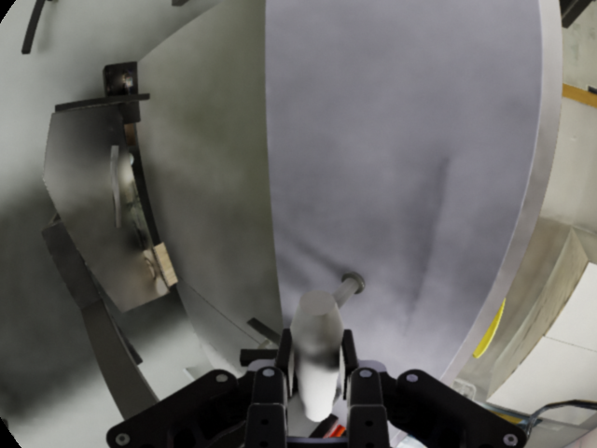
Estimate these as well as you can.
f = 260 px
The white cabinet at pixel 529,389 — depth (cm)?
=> 71.5 centimeters or so.
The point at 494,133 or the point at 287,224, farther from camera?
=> The point at 287,224, it's more distant.
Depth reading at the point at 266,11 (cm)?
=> 10.6 centimeters, roughly.
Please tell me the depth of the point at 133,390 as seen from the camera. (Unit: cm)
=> Somewhere near 34.7 centimeters.
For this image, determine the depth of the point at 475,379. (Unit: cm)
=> Maybe 126.2 centimeters.
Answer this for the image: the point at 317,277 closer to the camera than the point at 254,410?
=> No
